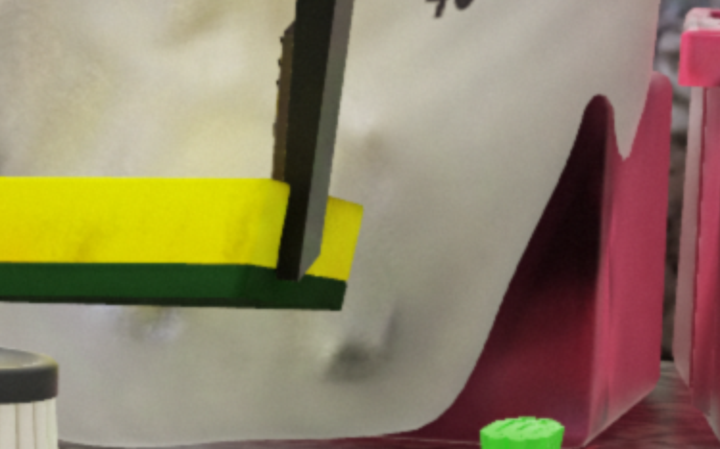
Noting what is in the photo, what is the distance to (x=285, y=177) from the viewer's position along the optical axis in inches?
31.46

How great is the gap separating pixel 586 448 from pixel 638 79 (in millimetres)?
84

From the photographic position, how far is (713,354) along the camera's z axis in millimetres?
1007

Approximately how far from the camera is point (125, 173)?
0.897 meters

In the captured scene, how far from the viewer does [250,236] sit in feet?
2.552

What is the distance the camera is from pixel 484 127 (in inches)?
36.12

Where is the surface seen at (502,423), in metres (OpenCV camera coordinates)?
(0.028, 0.039, 0.858)

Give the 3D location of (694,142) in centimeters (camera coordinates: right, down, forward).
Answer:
(8.4, -2.1, 110.3)

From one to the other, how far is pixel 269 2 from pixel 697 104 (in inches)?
9.02

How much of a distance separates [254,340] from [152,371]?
22 millimetres

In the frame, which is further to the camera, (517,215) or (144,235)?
(517,215)

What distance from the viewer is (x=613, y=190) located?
958 mm

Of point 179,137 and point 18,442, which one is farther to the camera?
point 179,137

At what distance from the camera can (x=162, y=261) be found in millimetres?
780

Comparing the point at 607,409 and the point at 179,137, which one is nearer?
the point at 179,137

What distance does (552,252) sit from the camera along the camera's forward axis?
0.944 m

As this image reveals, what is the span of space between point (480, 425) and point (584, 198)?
55mm
